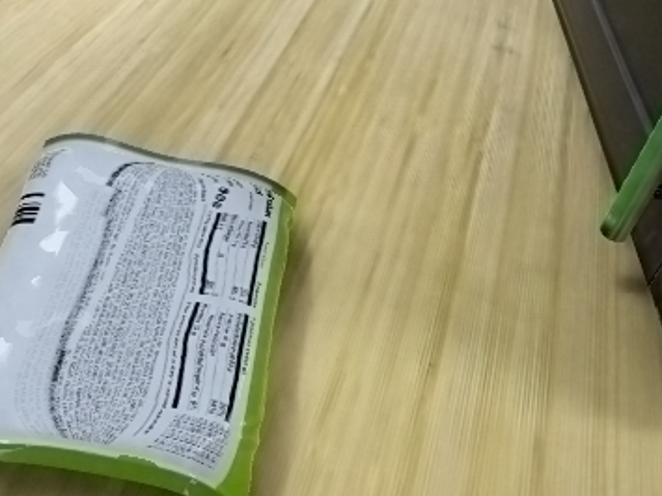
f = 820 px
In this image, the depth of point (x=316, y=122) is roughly 47.0 centimeters.
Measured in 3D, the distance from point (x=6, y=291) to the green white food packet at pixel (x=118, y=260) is 4.0 centimeters.
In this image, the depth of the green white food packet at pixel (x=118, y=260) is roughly 31.9 centimeters.
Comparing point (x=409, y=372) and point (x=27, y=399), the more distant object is point (x=409, y=372).
